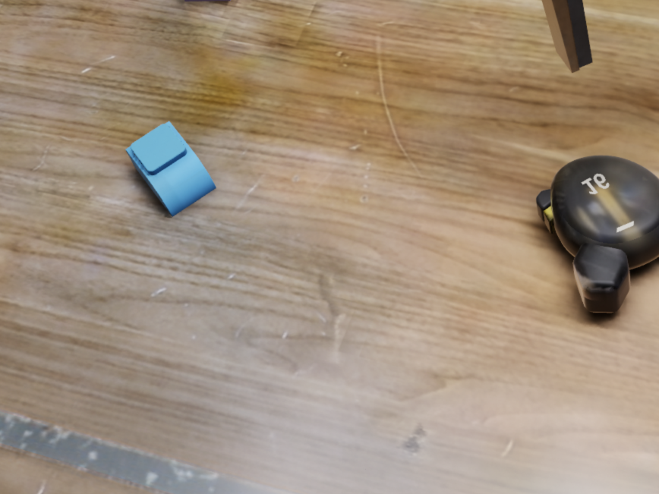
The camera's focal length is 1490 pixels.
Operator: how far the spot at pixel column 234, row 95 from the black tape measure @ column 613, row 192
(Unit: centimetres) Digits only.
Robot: 25.6
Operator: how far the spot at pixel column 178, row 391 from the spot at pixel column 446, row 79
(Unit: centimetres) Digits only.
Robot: 24.9
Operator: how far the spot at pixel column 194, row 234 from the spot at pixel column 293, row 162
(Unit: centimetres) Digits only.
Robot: 7.3
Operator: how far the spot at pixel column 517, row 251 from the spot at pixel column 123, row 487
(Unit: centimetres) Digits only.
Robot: 25.0
